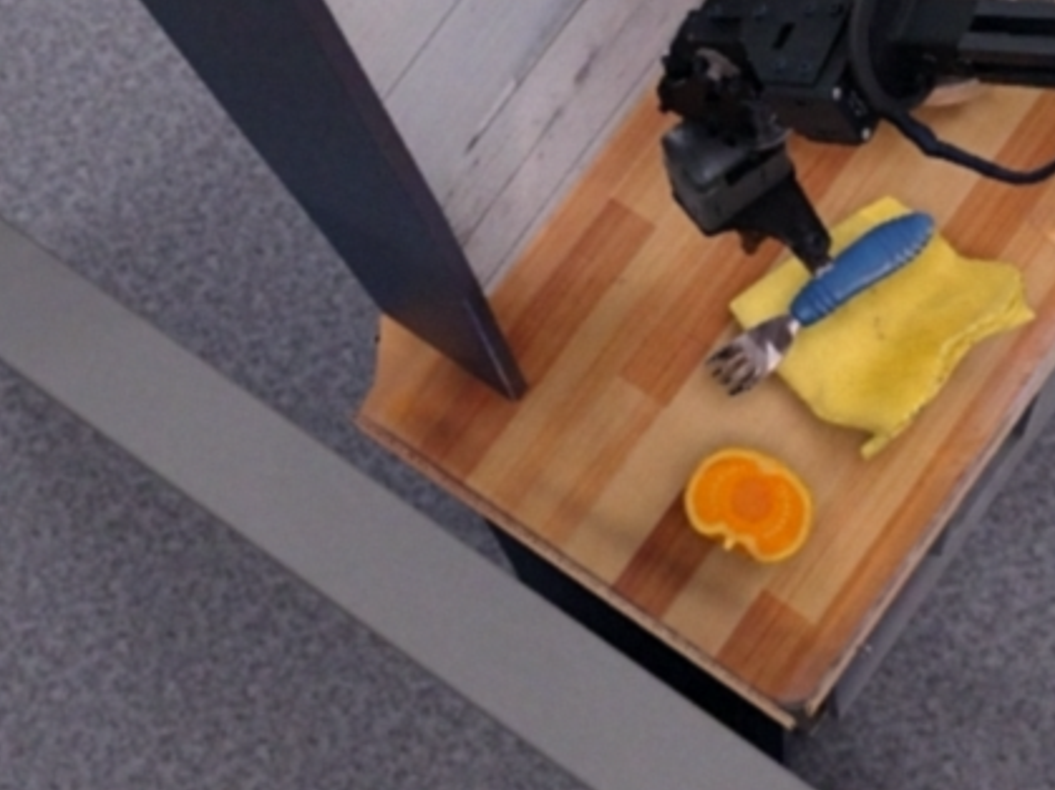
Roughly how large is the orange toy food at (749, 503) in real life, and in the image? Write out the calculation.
True size: about 6.1 cm
Opposite edges: (692, 475), (808, 532)
Size in pixels = sqrt((808 - 692)^2 + (532 - 475)^2) = 129 px
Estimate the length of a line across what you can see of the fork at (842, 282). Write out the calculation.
True size: about 11.4 cm
Opposite edges: (746, 359), (930, 214)
Size in pixels = sqrt((930 - 746)^2 + (359 - 214)^2) = 234 px
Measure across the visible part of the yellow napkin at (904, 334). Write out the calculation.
True size: about 11.2 cm
Opposite edges: (813, 413), (989, 261)
Size in pixels = sqrt((989 - 813)^2 + (413 - 261)^2) = 233 px
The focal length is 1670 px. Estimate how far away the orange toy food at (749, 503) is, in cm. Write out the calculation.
Depth = focal length * true size / size in pixels = 1670 * 6.1 / 129 = 79.0 cm
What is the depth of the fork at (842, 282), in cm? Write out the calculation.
Depth = focal length * true size / size in pixels = 1670 * 11.4 / 234 = 81.4 cm
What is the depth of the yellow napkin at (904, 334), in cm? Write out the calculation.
Depth = focal length * true size / size in pixels = 1670 * 11.2 / 233 = 80.3 cm
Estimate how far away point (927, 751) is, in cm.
137.5
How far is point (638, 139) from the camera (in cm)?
86.4
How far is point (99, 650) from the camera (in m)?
1.451
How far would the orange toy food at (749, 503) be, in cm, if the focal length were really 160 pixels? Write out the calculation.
Depth = focal length * true size / size in pixels = 160 * 6.1 / 129 = 7.6 cm
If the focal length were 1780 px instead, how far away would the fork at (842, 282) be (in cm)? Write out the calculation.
Depth = focal length * true size / size in pixels = 1780 * 11.4 / 234 = 86.7 cm
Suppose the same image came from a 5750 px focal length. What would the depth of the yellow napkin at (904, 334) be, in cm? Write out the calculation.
Depth = focal length * true size / size in pixels = 5750 * 11.2 / 233 = 276.4 cm
